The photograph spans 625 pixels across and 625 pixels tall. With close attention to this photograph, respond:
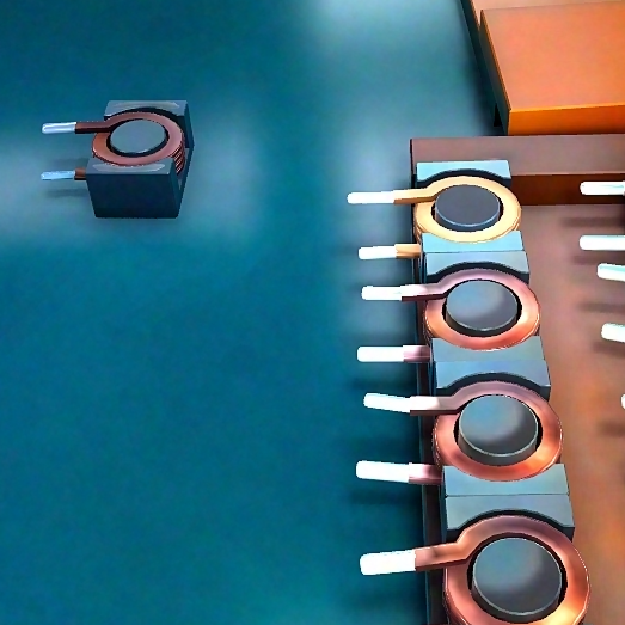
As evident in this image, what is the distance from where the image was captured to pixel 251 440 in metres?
0.243

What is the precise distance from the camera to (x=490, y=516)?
19.8 cm

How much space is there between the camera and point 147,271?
0.283 metres

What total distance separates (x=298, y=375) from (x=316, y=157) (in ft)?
0.269

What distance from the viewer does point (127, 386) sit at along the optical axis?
0.256m

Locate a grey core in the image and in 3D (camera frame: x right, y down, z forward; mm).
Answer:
[135, 135], at (-48, -48, 297)

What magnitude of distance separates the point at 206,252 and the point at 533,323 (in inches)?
3.73

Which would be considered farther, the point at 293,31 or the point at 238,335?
the point at 293,31

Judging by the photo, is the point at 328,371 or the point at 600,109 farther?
the point at 600,109

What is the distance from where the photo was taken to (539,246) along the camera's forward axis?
26.8cm

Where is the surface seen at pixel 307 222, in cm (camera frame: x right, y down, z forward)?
(-0.1, -2.4, 29.3)

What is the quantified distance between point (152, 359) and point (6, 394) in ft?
0.112

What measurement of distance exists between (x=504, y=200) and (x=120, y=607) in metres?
0.125

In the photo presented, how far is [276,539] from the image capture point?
0.225 m

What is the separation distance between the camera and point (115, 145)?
0.968 ft

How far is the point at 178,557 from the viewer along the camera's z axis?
8.78 inches

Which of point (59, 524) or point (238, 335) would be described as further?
point (238, 335)

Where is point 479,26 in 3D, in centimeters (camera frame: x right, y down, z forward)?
(4.9, -8.4, 32.5)
